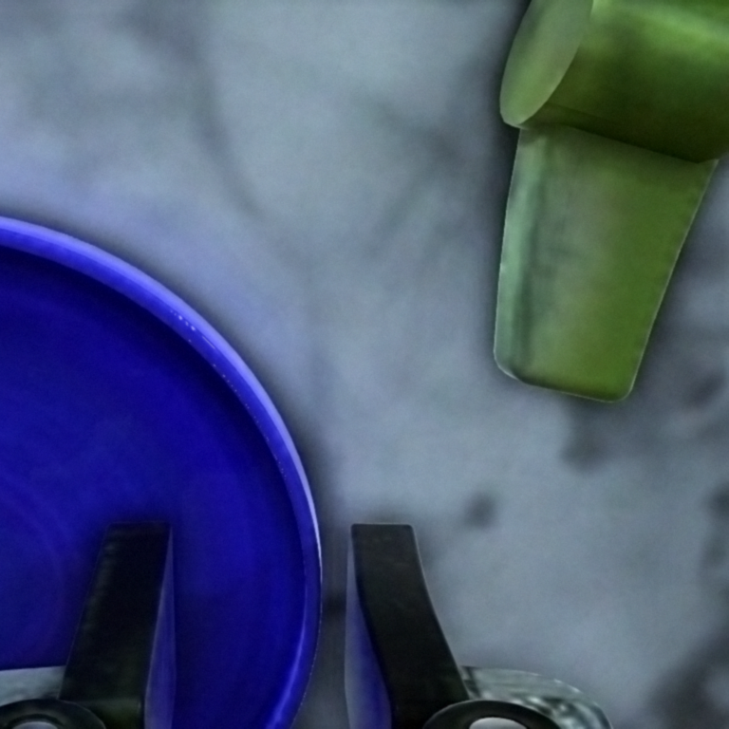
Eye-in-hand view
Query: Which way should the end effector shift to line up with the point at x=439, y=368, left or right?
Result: Right.
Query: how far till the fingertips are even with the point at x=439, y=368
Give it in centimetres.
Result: 0.8 cm.
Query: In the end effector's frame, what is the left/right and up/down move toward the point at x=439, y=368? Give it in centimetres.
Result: Right: 2.0 cm and up: 2.5 cm.
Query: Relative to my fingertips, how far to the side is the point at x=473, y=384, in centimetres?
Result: Right: 2.4 cm.
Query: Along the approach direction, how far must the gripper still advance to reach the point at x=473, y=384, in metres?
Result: 0.008 m.
